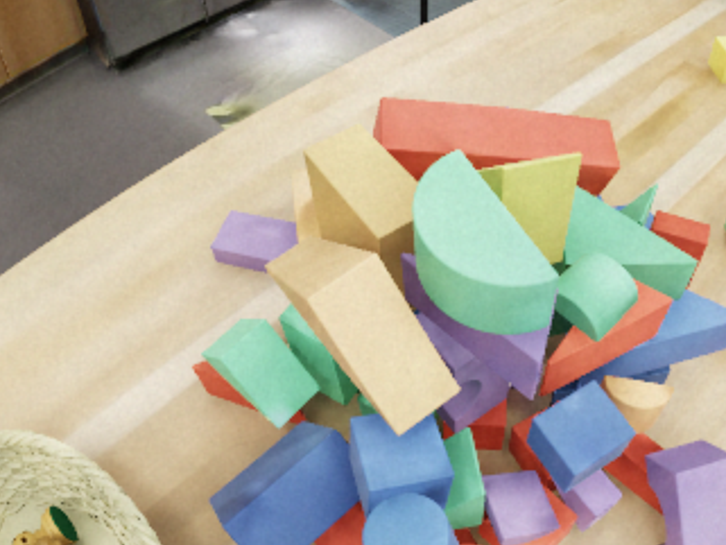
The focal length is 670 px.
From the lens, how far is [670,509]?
0.303 meters

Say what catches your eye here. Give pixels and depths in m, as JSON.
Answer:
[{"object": "blue block", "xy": [396, 525], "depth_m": 0.273}, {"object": "green block", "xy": [455, 238], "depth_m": 0.259}, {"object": "purple block", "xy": [702, 471], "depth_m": 0.291}]

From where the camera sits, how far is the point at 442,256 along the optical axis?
254mm

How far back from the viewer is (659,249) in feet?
1.107

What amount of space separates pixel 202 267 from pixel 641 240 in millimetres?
317

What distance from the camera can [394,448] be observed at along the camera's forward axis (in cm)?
29.0

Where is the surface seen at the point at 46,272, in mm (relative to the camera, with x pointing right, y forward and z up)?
(-262, 517, -3)

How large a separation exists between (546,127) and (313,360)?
0.200 meters

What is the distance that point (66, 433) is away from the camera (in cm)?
42.9

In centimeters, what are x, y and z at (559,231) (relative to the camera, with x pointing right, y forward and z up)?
(9.5, 31.5, 2.0)

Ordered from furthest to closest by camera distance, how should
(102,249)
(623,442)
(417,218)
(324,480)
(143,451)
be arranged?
(102,249)
(143,451)
(324,480)
(623,442)
(417,218)

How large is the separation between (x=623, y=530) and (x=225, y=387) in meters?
0.254

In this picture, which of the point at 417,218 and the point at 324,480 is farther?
the point at 324,480

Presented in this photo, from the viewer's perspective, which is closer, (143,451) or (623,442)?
(623,442)

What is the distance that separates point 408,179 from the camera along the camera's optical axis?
32.8cm

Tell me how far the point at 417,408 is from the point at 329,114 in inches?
14.61

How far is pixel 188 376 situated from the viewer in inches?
17.64

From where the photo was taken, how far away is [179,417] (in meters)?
0.430
